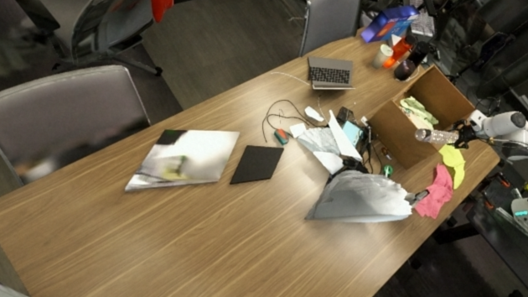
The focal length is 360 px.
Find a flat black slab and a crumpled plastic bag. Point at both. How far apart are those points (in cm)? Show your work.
Flat black slab: at (265, 158), depth: about 176.3 cm
Crumpled plastic bag: at (380, 199), depth: about 160.6 cm
Offset across the image: about 54.7 cm
Depth offset = 176.3 - 160.6 = 15.7 cm
Distance = sqrt(offset across the image^2 + depth offset^2) = sqrt(54.7^2 + 15.7^2) = 56.9 cm
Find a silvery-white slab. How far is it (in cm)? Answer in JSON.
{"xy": [173, 168], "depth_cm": 159.2}
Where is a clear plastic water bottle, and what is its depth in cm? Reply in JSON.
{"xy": [429, 133], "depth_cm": 169.3}
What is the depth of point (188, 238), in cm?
152.0
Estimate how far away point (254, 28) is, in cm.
301.9
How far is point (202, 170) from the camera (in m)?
1.631
